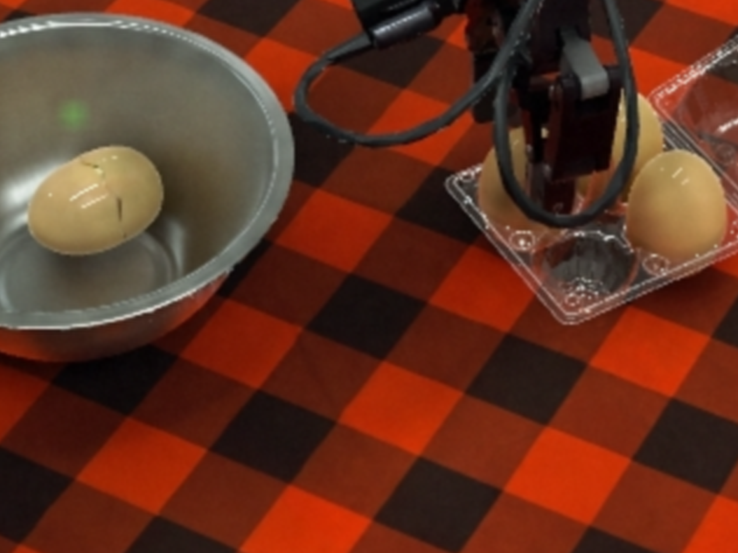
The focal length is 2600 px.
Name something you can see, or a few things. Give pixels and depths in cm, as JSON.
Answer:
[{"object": "beige oval food", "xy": [89, 225], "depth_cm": 116.8}]

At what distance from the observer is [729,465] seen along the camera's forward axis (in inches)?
43.47

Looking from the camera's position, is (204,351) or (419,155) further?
(419,155)

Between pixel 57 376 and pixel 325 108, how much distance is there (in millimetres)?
209

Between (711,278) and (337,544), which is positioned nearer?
(337,544)

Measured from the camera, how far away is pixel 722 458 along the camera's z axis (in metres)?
1.11

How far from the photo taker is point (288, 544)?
3.544 ft

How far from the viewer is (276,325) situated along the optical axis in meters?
1.17

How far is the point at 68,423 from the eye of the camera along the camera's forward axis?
44.44 inches

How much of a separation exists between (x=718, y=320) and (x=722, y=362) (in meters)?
0.03

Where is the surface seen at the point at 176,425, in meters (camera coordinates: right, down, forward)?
(-0.083, 0.065, 1.127)

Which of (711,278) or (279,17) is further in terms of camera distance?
(279,17)

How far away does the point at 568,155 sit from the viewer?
106.1 cm

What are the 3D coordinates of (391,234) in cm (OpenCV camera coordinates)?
(1.0, -2.0, 120.5)

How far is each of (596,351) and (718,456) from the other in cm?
7.9

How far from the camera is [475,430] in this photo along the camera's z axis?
44.14 inches

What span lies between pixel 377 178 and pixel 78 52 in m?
0.15

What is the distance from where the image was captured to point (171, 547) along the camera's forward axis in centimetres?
108.1
